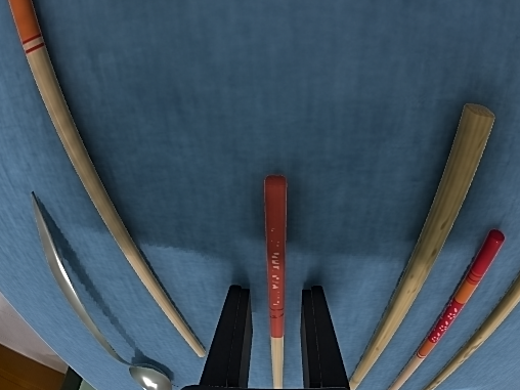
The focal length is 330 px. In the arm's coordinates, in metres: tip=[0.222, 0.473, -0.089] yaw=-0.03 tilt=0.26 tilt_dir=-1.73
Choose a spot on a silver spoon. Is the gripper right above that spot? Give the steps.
Silver spoon: at (162, 382)
Where the gripper would land: (276, 302)
Error right in the picture ≈ -0.074 m
Error up in the picture ≈ -0.097 m
Picture right, in the arm's axes = (cos(yaw), sin(yaw)) = (cos(-0.03), sin(-0.03)) = (1.000, -0.030)
Picture up, in the arm's axes = (-sin(yaw), cos(yaw)) = (0.030, 1.000)
Move = error right × picture right + error up × picture up = -0.074 × (1.000, -0.030) + (-0.097) × (0.030, 1.000) = (-0.077, -0.095) m
Target = tip + move = (0.222, 0.473) + (-0.077, -0.095) = (0.145, 0.378) m
Length of the move = √((-0.077)² + (-0.095)²) = 0.122 m
Lined up (within 0.02 m)? 0.122 ≥ 0.02, so no
